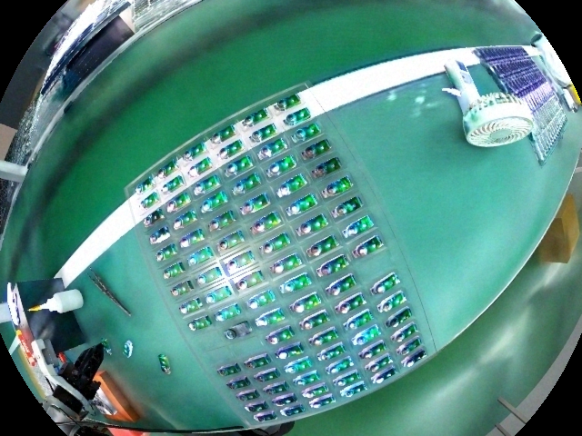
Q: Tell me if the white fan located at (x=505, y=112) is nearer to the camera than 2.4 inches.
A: no
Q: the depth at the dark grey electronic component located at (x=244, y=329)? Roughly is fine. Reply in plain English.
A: The distance from the camera to the dark grey electronic component located at (x=244, y=329) is 8 inches.
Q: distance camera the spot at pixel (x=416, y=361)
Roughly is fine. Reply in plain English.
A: The estimated depth of the spot at pixel (x=416, y=361) from the camera is 8 inches.
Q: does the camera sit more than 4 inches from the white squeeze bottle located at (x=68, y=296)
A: yes
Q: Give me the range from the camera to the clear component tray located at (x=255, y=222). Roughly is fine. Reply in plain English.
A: Along the camera's viewing axis, the clear component tray located at (x=255, y=222) is 9 inches out.
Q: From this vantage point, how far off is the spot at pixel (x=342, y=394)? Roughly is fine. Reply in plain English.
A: By my estimate, the spot at pixel (x=342, y=394) is 8 inches from the camera.
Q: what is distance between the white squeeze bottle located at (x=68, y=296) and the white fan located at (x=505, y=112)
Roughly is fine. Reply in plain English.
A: In the real scene, the white squeeze bottle located at (x=68, y=296) and the white fan located at (x=505, y=112) are separated by 27 inches, point to point.
